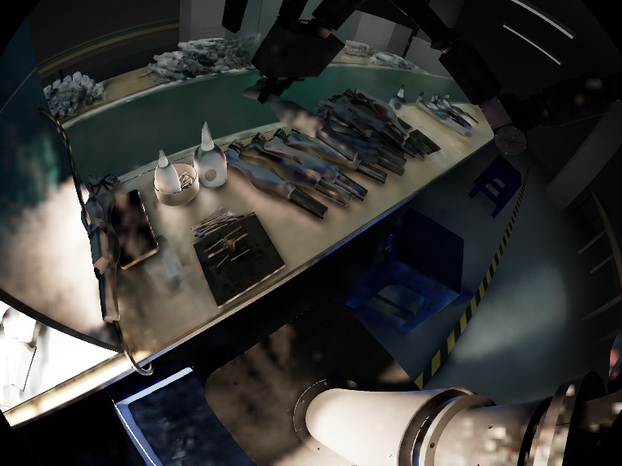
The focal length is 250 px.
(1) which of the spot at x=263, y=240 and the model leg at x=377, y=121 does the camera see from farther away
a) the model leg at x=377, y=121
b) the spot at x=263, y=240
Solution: a
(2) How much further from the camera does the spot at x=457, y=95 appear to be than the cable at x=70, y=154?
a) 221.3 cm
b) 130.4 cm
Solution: b
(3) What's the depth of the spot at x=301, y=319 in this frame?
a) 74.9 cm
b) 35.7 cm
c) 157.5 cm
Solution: a
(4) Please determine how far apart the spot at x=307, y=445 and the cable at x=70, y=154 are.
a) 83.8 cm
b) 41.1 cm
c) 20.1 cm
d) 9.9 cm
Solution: a
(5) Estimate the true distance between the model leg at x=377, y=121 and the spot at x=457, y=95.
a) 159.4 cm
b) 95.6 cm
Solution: a
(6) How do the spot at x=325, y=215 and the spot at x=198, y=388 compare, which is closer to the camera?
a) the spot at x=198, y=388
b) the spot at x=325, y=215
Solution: b
